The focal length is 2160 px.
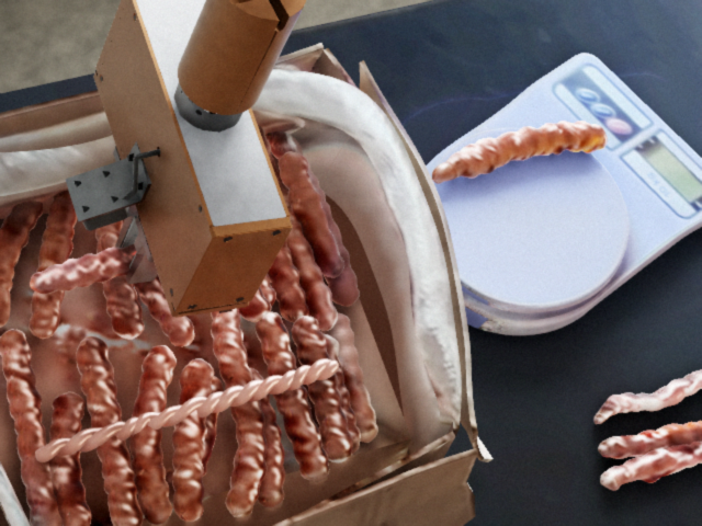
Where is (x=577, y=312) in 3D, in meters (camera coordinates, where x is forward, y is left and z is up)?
(1.411, -0.148, -0.033)

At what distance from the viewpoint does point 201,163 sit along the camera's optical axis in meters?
1.081

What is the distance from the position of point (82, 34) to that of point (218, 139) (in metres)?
1.309

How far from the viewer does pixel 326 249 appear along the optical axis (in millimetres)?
1265

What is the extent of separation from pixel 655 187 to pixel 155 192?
1.492 feet

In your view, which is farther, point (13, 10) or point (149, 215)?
point (13, 10)

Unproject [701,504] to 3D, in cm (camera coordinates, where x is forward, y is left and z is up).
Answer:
(138.5, -22.4, -15.5)

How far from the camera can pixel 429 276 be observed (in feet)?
4.023

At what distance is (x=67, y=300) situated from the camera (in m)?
1.269

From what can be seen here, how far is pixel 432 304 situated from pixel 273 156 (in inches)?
6.72

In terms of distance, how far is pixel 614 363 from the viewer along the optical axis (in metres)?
1.424

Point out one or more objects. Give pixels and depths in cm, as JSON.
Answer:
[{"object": "thick copper twist", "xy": [581, 134], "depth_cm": 143.2}]

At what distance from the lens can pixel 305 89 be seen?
1271 millimetres

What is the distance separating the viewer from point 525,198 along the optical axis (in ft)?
4.681

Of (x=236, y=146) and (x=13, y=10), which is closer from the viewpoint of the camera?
(x=236, y=146)

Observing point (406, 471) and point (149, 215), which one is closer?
point (149, 215)

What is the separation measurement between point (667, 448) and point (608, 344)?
0.085 metres

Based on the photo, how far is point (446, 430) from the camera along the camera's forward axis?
1.218 metres
